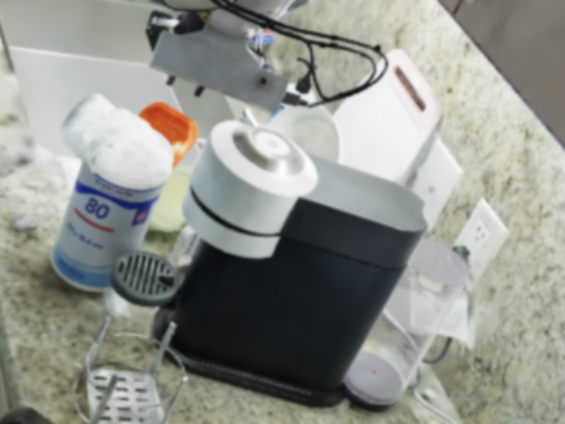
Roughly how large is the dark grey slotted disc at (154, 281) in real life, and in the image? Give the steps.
Actual size ≈ 9.0 cm
Edges: (110, 267), (179, 290)
Size in the image = √((179 − 110)² + (290 − 267)²) = 73 px
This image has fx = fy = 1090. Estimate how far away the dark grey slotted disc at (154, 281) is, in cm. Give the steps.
Distance = focal length × actual size ÷ size in the image = 1090 × 9.0 ÷ 73 = 134.4 cm
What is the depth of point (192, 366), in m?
1.38
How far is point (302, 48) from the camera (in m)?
2.01
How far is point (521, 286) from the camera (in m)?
1.44
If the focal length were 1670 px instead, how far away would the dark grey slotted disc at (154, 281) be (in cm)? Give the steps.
Distance = focal length × actual size ÷ size in the image = 1670 × 9.0 ÷ 73 = 205.9 cm
